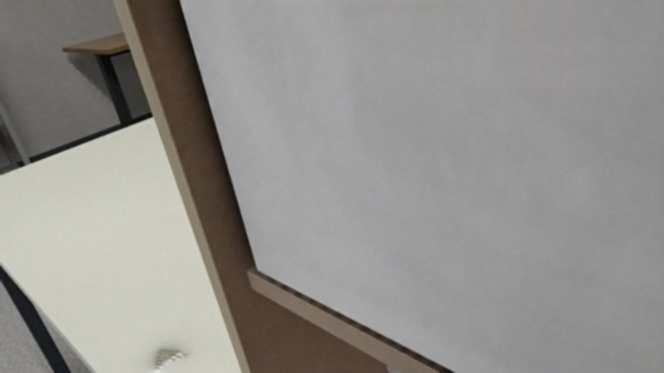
> Of point (404,148) and point (62,173), is the latter farther from the camera? (Y/N)
Y
> How far back from the lens is point (640,97)?
about 6.8 centimeters
> What is the distance between the camera and point (38,325)?
about 136.7 centimeters
> Can you see whether point (588,320) or point (207,151) is farther from the camera?
point (207,151)
